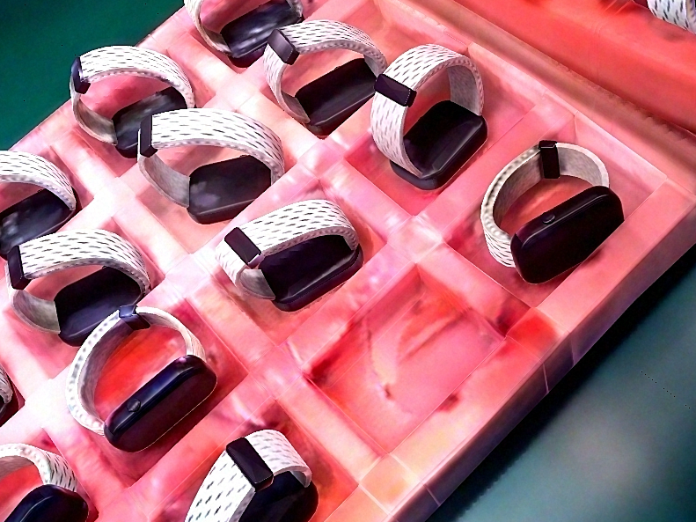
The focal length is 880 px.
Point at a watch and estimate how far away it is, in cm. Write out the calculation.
Location: (316, 238)
Edges: (236, 287), (348, 219)
Apparent span = √((348 − 236)² + (287 − 219)²) = 131 px
Actual span ≈ 6.3 cm
Depth = focal length × actual span / apparent span = 880 × 6.3 / 131 = 42.3 cm
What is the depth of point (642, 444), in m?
0.378
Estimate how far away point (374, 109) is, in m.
0.432
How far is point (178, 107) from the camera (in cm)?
51.8
